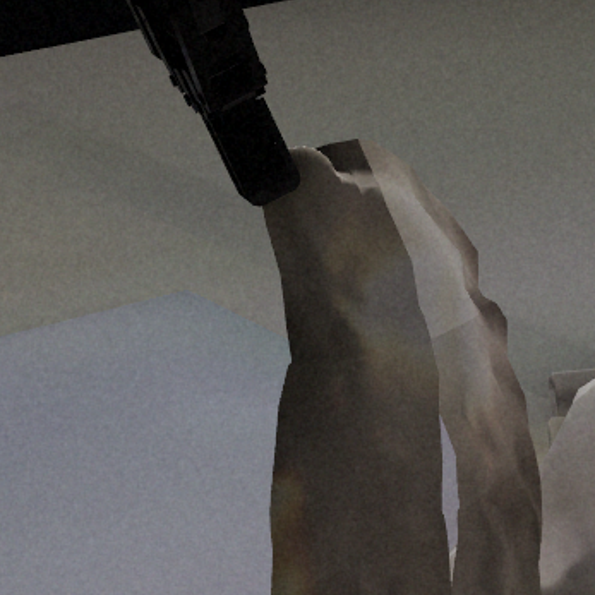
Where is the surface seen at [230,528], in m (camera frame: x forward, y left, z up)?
(2.379, 0.043, -0.148)

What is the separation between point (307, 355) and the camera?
1.423 metres

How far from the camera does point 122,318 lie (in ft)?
9.050

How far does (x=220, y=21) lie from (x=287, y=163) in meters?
0.081

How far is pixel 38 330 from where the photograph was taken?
273.5cm

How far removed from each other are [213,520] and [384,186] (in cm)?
99.1

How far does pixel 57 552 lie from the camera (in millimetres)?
2348

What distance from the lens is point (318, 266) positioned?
1.416 m

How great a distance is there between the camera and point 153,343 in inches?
106.51

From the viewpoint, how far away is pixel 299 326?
1.422 metres

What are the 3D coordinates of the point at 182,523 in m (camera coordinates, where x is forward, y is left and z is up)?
(2.388, 0.074, -0.145)

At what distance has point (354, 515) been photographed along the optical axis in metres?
1.424

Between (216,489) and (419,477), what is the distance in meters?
1.023

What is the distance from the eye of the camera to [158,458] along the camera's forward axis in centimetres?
249.4

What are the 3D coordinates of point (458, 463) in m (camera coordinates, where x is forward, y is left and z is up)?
(1.432, -0.062, -0.064)
